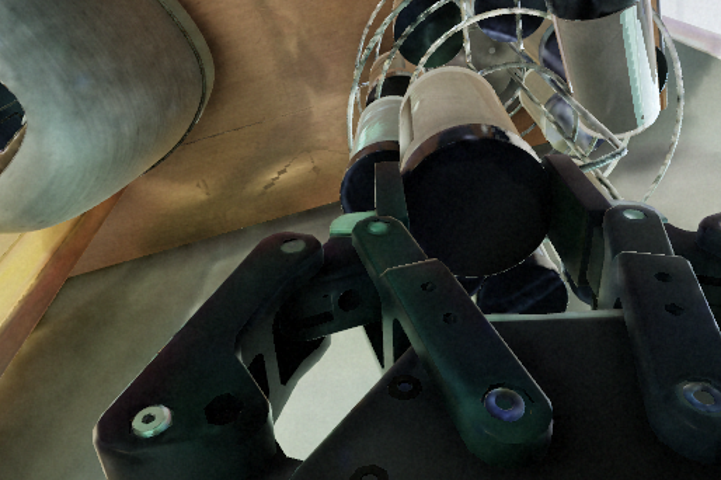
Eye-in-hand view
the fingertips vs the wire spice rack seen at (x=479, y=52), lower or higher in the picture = lower
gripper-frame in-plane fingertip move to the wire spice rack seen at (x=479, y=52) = right by 59 mm; down by 24 mm
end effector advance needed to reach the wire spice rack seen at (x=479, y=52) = 302 mm
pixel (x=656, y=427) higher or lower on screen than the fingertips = lower
